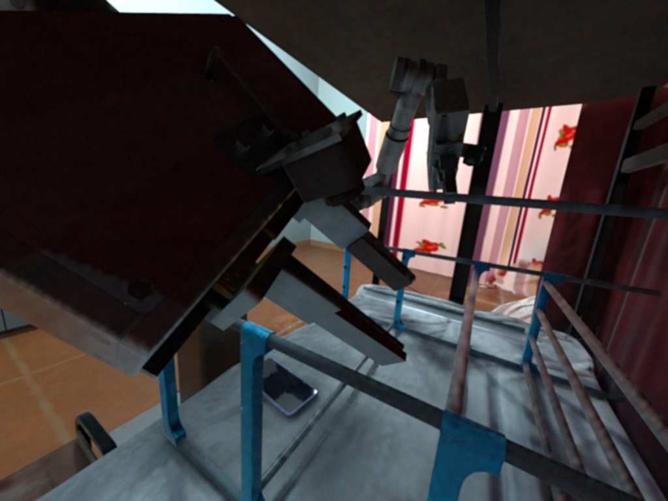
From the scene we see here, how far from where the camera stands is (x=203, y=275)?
65mm

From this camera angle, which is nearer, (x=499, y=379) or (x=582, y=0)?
(x=582, y=0)

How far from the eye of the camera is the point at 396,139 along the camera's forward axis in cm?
61.7

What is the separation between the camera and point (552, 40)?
1.681 ft

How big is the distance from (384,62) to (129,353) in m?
0.79

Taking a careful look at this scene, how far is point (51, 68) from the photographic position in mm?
65

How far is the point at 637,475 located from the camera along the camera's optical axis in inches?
15.74

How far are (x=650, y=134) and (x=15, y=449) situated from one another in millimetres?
2078

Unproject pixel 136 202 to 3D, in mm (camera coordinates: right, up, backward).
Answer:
(-49, 12, -63)

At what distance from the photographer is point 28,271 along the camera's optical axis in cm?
4.7

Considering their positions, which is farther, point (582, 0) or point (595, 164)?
point (595, 164)

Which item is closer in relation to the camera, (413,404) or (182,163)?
(182,163)

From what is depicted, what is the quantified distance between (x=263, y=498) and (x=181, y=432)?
170mm

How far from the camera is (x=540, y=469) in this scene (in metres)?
0.14

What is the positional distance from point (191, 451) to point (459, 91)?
25.64 inches

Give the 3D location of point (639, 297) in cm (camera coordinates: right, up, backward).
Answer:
(73.8, -11.3, -61.4)

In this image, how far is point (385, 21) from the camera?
495 mm
